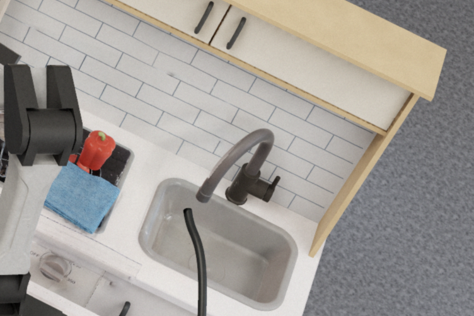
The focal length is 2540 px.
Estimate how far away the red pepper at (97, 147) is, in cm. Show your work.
True size ≈ 6.0 cm
Endpoints: (85, 166), (106, 134)
Size in pixels = √((106 − 85)² + (166 − 134)²) = 38 px
Distance from the camera = focal length × true size / size in pixels = 2540 × 6.0 / 38 = 401.1 cm
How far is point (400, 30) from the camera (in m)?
3.752
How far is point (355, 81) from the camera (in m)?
3.760
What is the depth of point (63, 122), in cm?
342.1
